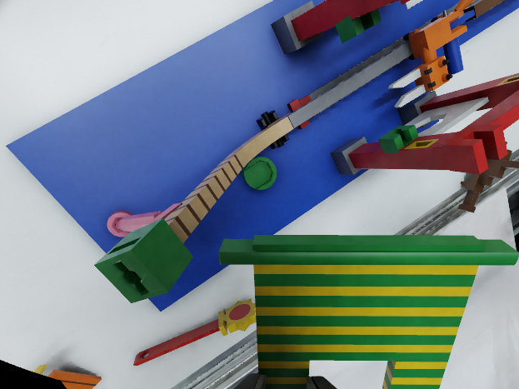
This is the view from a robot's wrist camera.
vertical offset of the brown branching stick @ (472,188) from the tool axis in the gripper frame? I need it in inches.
down by 1.2 in
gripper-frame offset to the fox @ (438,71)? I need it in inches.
right by 5.4 in, up by 4.1 in, forward by 8.6 in
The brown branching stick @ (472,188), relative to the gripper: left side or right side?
right
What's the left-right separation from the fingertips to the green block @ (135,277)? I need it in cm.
left by 6.6 cm
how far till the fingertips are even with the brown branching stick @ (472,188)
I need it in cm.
about 28.9 cm
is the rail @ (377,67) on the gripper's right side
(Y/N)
Y
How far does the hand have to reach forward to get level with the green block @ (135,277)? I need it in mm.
about 35 mm
